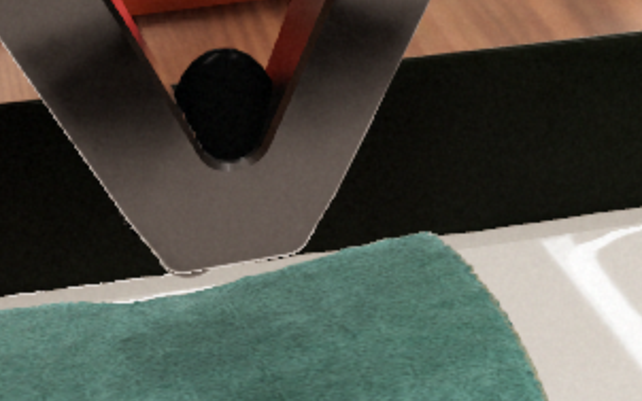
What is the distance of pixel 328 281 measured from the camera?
0.199 metres

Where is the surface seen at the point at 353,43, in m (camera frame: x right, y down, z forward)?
(0.003, -0.015, 0.116)

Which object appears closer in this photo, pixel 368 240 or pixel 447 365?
pixel 447 365

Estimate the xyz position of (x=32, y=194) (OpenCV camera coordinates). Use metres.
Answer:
(-0.053, -0.001, 0.233)

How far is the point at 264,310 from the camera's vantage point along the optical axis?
0.633ft

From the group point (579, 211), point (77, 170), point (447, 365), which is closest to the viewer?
point (447, 365)

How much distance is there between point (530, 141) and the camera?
246mm

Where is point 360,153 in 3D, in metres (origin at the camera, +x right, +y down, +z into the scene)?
(0.008, -0.009, 0.241)

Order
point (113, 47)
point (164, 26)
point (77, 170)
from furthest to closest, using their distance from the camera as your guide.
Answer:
1. point (164, 26)
2. point (77, 170)
3. point (113, 47)

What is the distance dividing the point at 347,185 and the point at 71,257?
54 millimetres

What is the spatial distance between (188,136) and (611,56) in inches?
5.71

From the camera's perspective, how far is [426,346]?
18.5 centimetres

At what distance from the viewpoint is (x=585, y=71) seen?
0.799ft

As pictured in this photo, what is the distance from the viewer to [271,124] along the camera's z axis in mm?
120

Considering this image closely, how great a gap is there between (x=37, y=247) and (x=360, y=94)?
0.428ft

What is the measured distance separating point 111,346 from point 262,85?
0.257ft

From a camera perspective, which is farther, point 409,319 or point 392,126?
point 392,126

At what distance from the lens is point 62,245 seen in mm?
237

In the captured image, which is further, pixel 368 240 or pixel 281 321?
pixel 368 240

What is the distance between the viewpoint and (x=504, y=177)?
0.814 ft

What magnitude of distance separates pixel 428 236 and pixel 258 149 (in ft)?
0.299

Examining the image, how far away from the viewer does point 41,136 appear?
22.9 centimetres

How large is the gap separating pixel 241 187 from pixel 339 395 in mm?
61
